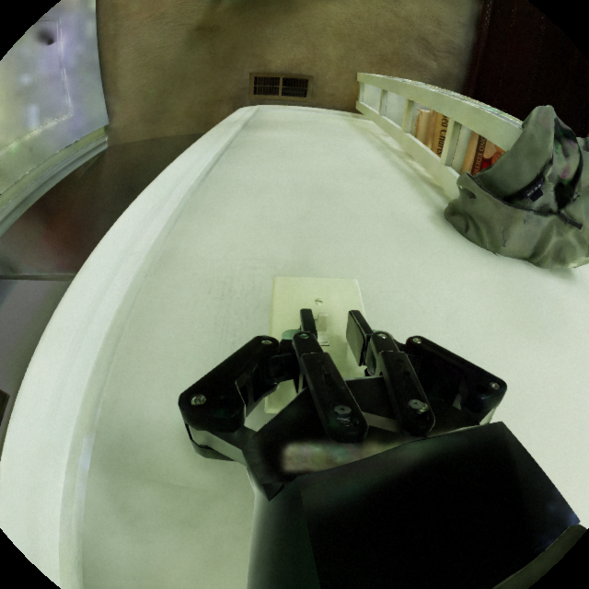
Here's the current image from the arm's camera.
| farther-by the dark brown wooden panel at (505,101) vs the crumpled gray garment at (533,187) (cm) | 36 |
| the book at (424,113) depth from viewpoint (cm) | 48 |
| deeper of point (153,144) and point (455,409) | point (153,144) |
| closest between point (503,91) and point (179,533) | point (179,533) |
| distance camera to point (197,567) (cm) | 8 |
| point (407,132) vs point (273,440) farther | point (407,132) |
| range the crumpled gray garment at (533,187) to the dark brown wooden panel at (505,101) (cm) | 89 |
